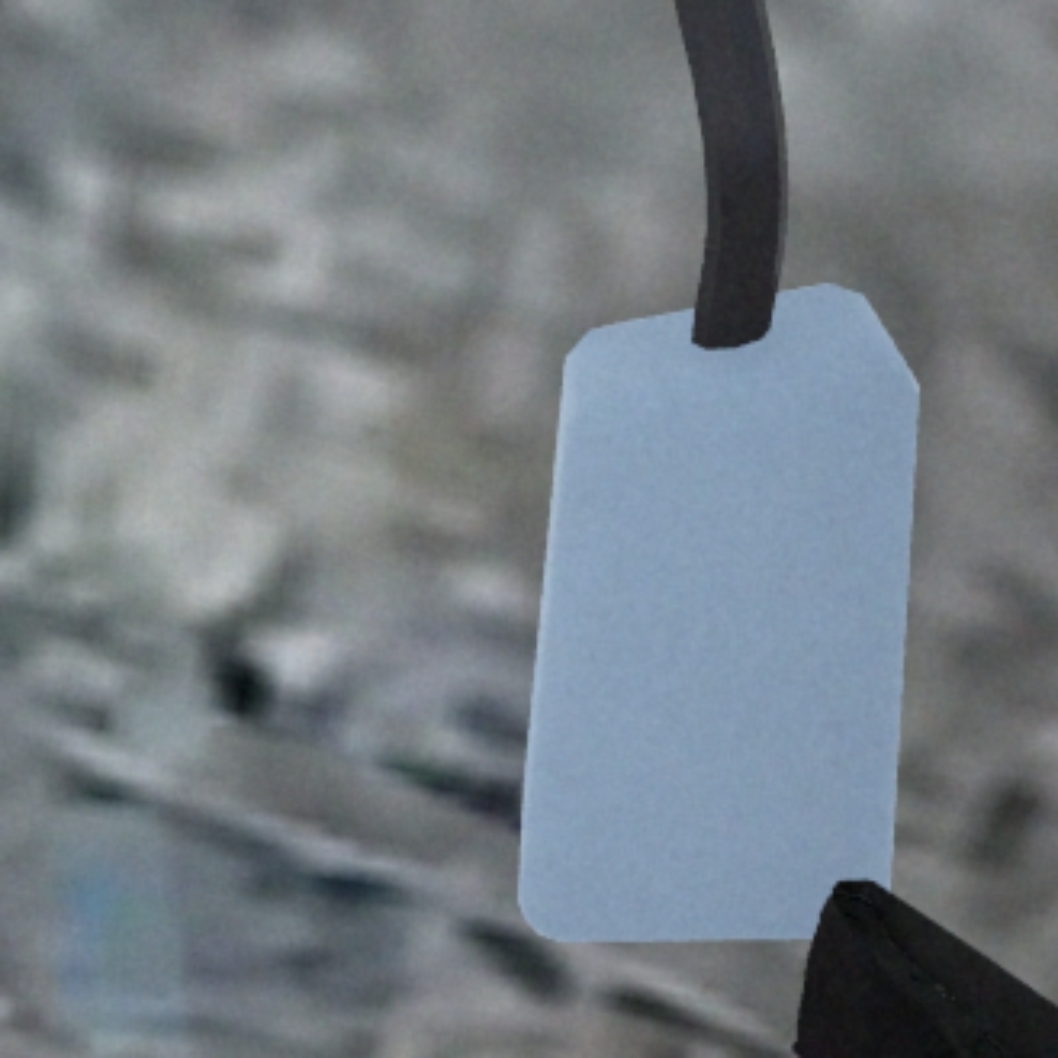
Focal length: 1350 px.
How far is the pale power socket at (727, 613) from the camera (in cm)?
11.8
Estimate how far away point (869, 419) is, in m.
0.106
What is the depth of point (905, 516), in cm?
11.2
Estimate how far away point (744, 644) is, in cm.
11.7
